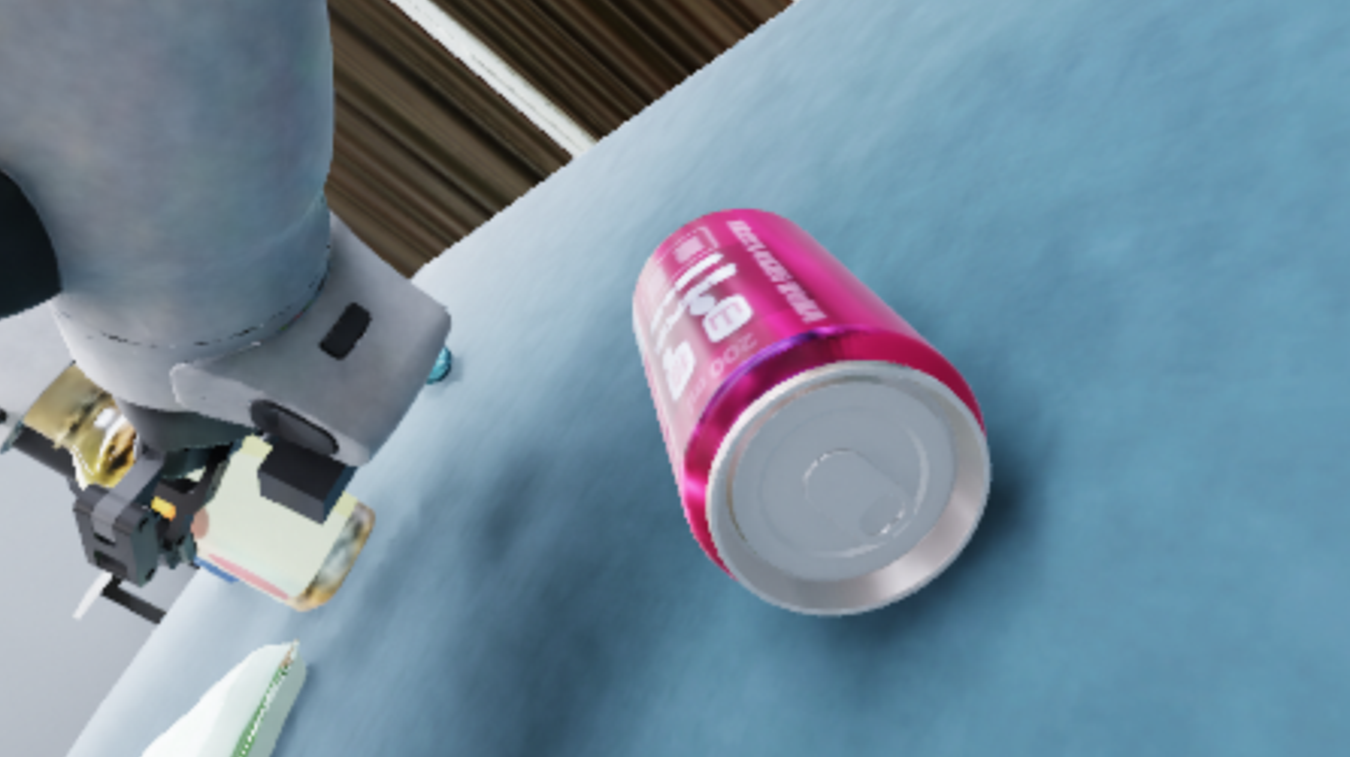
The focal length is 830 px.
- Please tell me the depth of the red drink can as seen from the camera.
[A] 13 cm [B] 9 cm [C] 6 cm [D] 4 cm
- [A] 13 cm
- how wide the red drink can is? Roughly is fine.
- 5 cm
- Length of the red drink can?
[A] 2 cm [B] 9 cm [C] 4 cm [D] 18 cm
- [B] 9 cm
